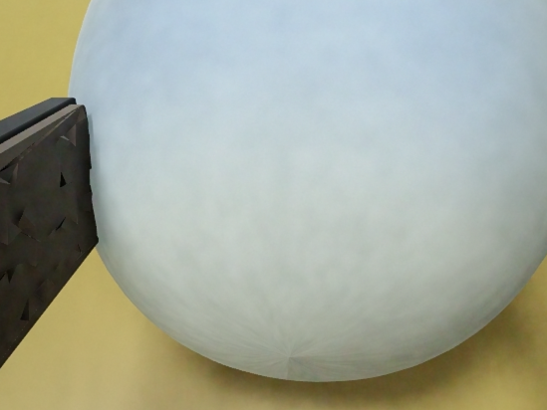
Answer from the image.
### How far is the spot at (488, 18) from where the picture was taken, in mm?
61

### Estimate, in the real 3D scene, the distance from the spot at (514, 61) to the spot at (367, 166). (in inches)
1.0

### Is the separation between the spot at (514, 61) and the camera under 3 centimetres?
No.

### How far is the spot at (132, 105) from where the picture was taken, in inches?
2.9

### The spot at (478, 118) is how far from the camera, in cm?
6.0

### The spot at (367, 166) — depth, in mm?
60

